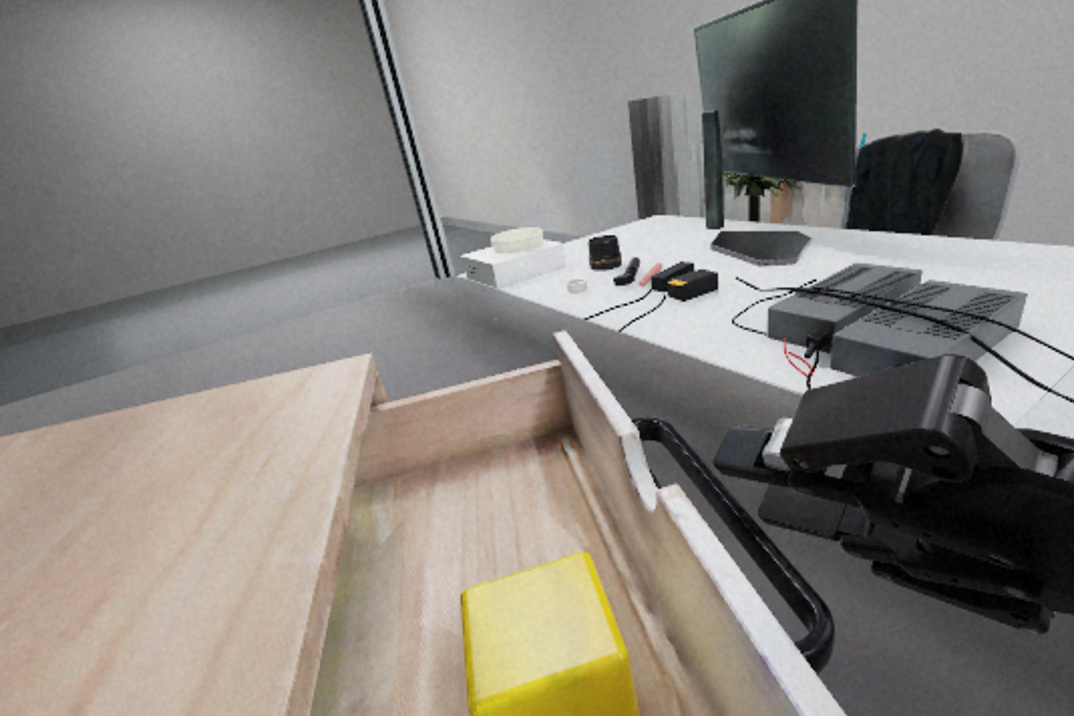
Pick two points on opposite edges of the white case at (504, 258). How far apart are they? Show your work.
True span ≈ 23.8 cm
Endpoints: (464, 271), (557, 243)
Span in pixels = √((557 - 464)² + (271 - 243)²) = 97 px
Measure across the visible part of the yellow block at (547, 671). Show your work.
True span ≈ 5.0 cm
Endpoints: (466, 699), (625, 646)
Span in pixels = √((625 - 466)² + (699 - 646)²) = 168 px
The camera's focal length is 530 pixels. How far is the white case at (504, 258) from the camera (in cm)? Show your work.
Distance = focal length × true span / span in pixels = 530 × 23.8 / 97 = 130.0 cm
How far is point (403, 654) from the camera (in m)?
0.235
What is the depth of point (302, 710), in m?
0.138
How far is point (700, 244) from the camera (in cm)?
130.1
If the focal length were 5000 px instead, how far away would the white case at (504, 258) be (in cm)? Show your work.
Distance = focal length × true span / span in pixels = 5000 × 23.8 / 97 = 1226.8 cm
